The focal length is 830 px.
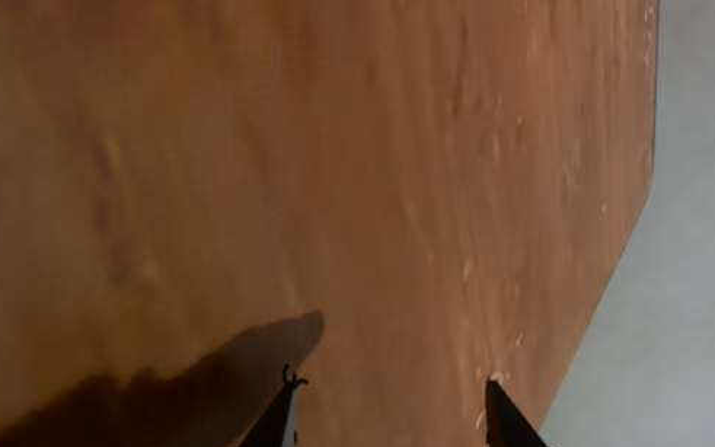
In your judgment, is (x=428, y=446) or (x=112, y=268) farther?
(x=428, y=446)

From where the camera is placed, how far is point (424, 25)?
203mm

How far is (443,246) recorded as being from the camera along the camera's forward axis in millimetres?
233

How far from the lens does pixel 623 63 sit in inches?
14.57

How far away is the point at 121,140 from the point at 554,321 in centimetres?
25.0

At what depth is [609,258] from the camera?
407 millimetres

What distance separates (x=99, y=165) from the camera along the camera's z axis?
12.3cm

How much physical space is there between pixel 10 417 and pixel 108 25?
57 millimetres

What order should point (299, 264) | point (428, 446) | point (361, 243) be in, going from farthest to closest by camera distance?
point (428, 446) > point (361, 243) > point (299, 264)

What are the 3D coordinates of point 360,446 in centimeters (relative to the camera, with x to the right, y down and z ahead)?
(0.1, 5.7, 20.9)

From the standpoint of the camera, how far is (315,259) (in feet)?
0.581

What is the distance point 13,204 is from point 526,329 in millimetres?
231

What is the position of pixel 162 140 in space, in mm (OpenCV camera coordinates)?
(-31, -13, 133)

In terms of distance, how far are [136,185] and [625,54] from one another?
294 mm

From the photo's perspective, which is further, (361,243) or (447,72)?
(447,72)

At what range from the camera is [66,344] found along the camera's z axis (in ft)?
0.403

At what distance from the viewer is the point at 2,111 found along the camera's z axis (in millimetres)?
108

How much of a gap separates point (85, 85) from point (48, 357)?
40 millimetres

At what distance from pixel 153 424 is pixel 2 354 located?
3.5cm

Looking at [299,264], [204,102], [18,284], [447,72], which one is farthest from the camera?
[447,72]

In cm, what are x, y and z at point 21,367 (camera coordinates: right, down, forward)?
(-4.7, 2.0, 11.6)

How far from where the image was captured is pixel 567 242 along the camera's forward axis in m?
0.339

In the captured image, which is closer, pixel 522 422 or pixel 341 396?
pixel 522 422
